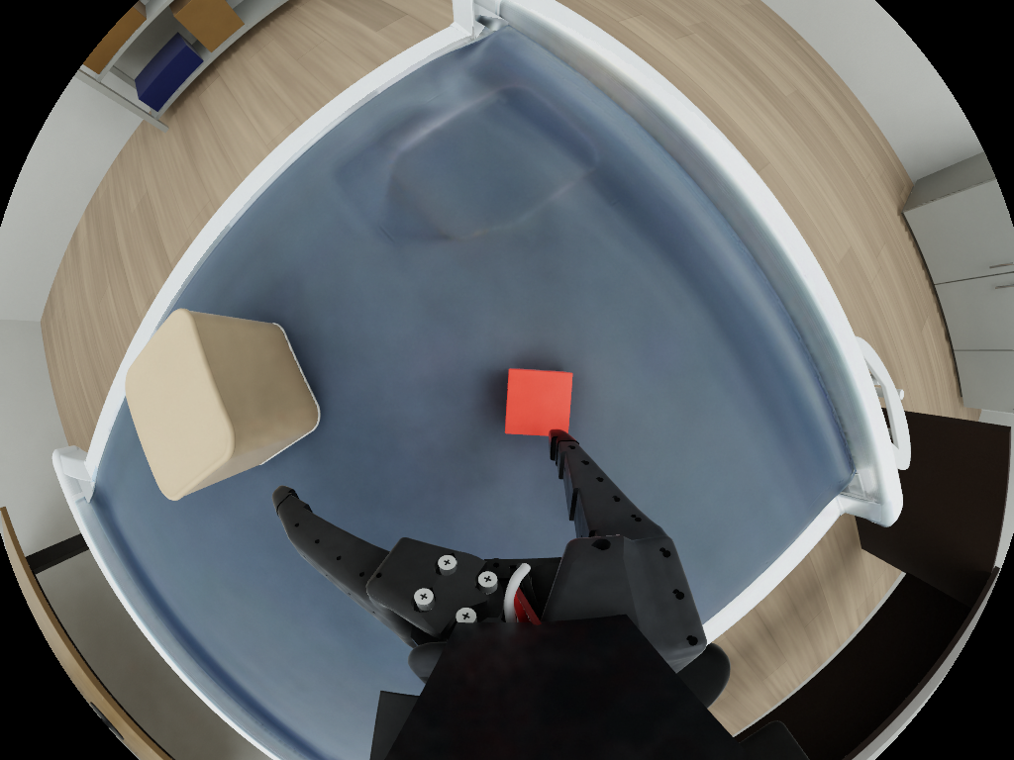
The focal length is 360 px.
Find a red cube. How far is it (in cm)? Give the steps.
Pixel: (531, 410)
Opposite edges: (536, 435), (540, 370)
Size in the image = sqrt((540 - 536)^2 + (435 - 370)^2) = 65 px
Real size ≈ 3.0 cm
Distance = focal length * real size / size in the image = 360 * 3.0 / 65 = 16.6 cm
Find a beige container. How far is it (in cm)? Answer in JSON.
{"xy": [237, 377], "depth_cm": 13.4}
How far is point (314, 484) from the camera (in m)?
0.199
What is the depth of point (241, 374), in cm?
13.8
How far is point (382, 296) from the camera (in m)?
0.193
